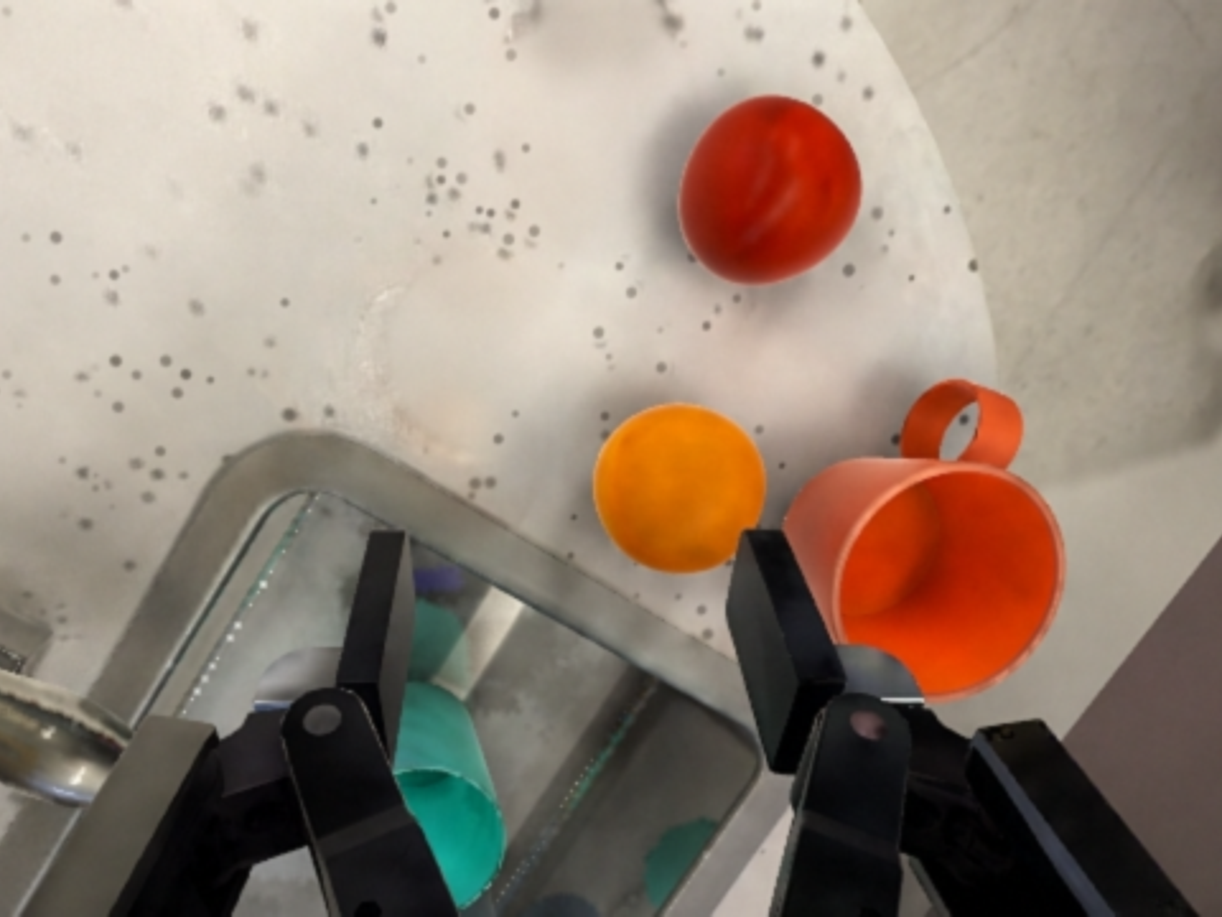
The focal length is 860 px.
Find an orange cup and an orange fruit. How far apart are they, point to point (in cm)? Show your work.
Orange cup: pixel (961, 536), depth ≈ 23.0 cm
Orange fruit: pixel (663, 520), depth ≈ 19.2 cm
Difference in the image plane ≈ 8.6 cm
Depth difference = 23.0 − 19.2 = 3.8 cm
Straight-line distance = √(difference in the image plane² + depth difference²) = √(8.6² + 3.8²) = 9.4 cm
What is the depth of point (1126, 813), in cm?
97.2
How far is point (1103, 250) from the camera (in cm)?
83.7
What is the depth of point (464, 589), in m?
0.30
